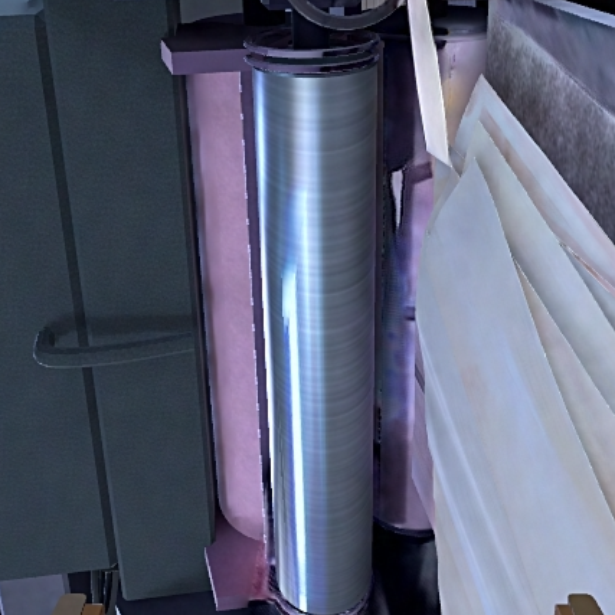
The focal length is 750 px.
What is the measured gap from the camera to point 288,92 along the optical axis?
1061mm

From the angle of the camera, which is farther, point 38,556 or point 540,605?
point 38,556

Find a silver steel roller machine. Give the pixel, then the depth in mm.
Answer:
(317, 560), 1549 mm

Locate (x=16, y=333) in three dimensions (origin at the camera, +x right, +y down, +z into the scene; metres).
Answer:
(-0.553, 0.037, 1.467)

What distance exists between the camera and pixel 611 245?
66.8 centimetres

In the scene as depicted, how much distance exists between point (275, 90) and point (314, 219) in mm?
212

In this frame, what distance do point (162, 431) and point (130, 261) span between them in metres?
0.383

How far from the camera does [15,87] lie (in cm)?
122.5

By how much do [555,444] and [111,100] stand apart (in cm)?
90.8

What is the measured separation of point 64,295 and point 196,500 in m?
0.540

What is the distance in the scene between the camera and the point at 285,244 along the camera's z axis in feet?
3.949

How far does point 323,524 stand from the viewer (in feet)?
4.923

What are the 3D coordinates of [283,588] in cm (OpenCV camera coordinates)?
(-5.2, 53.0, 165.2)

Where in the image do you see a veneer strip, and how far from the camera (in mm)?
(438,130), 985 mm

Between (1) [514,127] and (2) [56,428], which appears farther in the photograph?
(2) [56,428]

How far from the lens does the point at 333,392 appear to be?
1.344 m

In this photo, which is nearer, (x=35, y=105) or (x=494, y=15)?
(x=494, y=15)

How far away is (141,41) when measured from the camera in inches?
47.11

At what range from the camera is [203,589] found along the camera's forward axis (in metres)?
1.833
